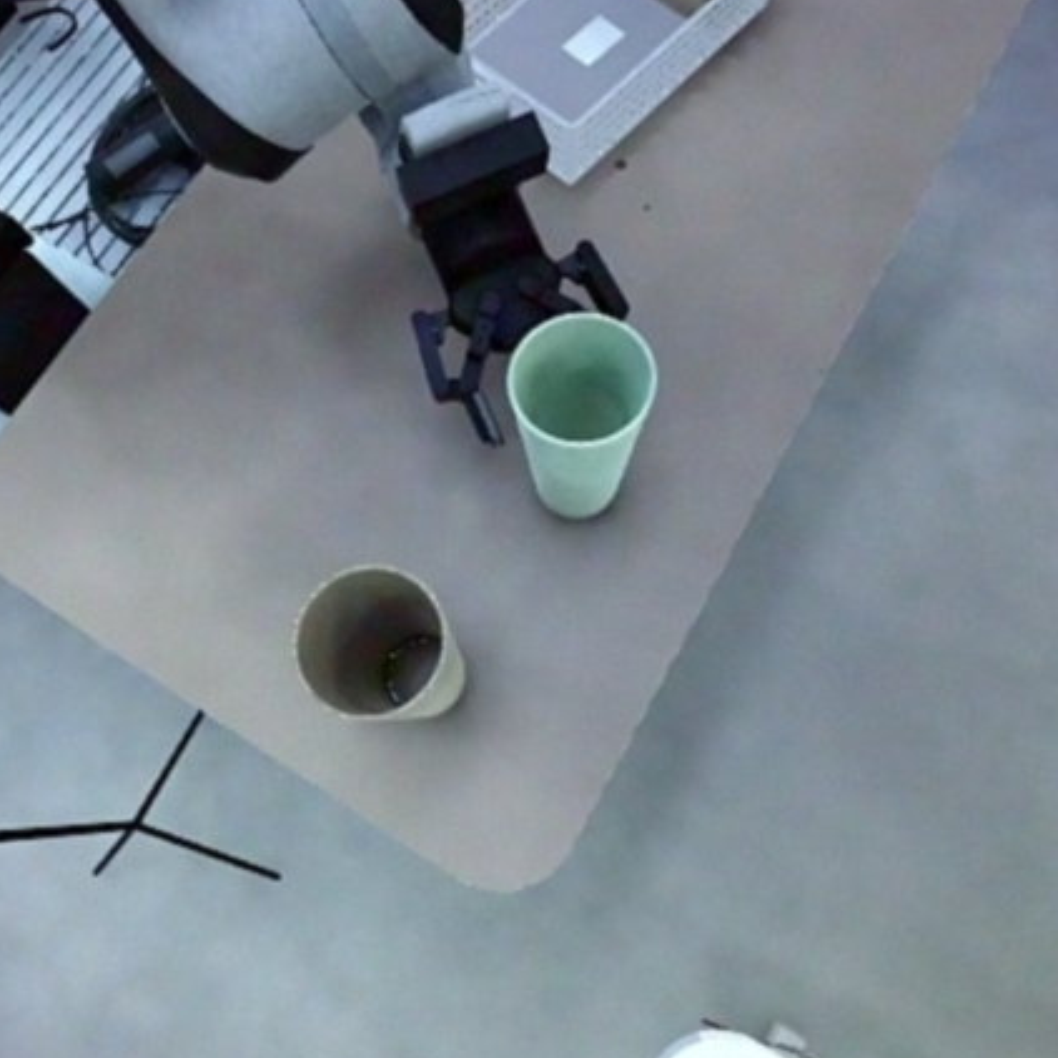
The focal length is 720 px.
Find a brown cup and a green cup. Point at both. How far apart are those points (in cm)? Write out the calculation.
Brown cup: at (389, 645), depth ≈ 54.4 cm
Green cup: at (600, 394), depth ≈ 50.9 cm
Gap in the image plane ≈ 23.7 cm
Depth gap = 54.4 − 50.9 = 3.5 cm
Straight-line distance = √(gap in the image plane² + depth gap²) = √(23.7² + 3.5²) = 24.0 cm
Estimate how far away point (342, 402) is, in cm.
61.6
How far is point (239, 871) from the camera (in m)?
1.431
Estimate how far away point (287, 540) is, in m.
0.591
